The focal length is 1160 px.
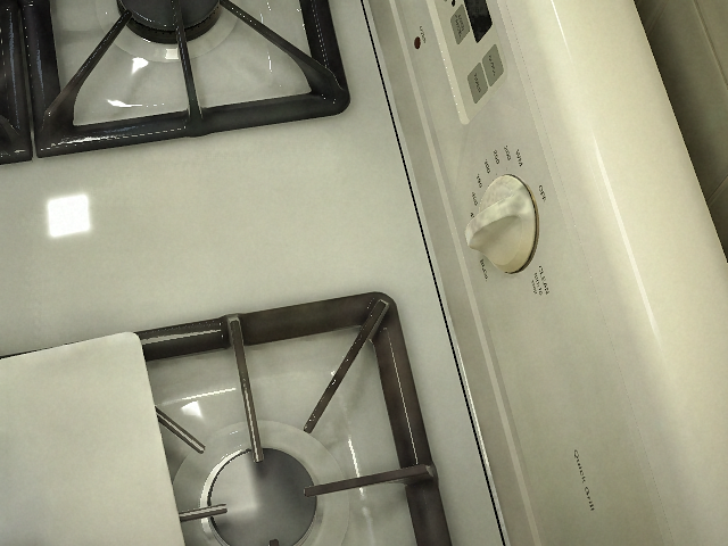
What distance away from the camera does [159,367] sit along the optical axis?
776 mm

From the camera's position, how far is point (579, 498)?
0.565 meters

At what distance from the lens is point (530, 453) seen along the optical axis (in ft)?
1.973

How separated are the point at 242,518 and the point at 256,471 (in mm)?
31

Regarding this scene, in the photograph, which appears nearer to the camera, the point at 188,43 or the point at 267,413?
the point at 267,413

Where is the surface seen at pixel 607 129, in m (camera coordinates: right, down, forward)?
(0.116, -0.068, 0.548)

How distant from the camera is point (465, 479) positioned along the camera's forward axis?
75.6 centimetres

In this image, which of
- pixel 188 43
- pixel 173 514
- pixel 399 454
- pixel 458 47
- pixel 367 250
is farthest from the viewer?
pixel 188 43

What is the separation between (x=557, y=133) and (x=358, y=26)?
35.0cm

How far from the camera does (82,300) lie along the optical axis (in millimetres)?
778

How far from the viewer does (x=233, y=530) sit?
72.7cm

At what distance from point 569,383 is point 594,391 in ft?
0.066

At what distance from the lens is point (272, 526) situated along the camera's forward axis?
2.394 ft

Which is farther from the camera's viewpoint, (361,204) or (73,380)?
(361,204)

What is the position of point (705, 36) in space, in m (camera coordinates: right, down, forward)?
(0.180, -0.125, 0.610)

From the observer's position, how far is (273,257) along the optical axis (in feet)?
2.631

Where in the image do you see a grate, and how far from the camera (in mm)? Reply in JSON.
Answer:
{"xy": [49, 102], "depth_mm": 822}

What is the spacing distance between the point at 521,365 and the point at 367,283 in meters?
0.215
